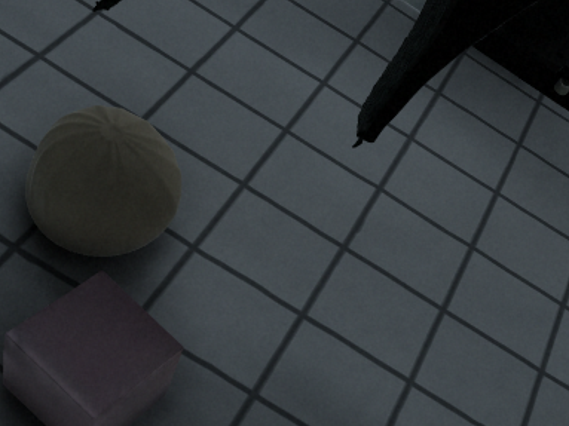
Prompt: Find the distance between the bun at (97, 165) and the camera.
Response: 27.3 cm

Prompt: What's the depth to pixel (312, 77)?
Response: 39.0 cm

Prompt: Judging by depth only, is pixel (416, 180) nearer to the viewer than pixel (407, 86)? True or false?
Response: false

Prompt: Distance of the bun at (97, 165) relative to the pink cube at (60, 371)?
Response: 7.3 cm

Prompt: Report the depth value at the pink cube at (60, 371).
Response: 23.0 cm

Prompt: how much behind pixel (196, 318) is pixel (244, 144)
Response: 5.8 cm

